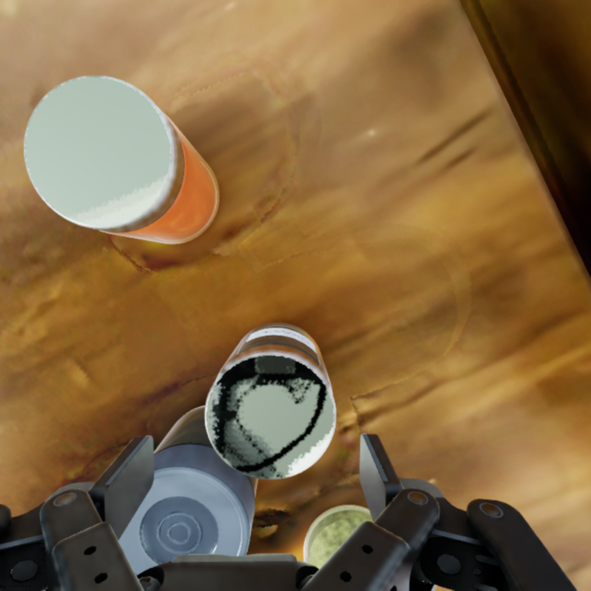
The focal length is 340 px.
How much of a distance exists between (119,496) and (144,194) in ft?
0.420

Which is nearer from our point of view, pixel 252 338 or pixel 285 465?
pixel 285 465

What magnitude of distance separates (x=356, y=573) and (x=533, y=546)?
0.046 m

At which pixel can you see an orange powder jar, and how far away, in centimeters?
(197, 183), 20.3 centimeters

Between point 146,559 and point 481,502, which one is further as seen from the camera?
point 146,559

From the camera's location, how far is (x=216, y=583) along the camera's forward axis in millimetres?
75

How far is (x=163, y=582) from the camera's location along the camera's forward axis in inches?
2.97

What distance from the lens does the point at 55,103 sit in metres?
0.162

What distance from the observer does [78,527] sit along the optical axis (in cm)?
8.7

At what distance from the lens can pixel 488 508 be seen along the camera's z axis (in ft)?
0.308

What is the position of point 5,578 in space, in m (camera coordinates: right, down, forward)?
(-0.075, 0.073, 0.089)

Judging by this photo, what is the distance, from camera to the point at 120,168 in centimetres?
16.5

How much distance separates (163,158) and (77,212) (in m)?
0.050

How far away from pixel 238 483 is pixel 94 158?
19.1 centimetres

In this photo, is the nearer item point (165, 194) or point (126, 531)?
point (165, 194)

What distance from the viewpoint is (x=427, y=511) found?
9.5cm

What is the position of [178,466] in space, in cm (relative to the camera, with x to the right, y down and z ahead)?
(-6.5, 9.6, 19.1)

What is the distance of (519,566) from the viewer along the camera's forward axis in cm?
7.6
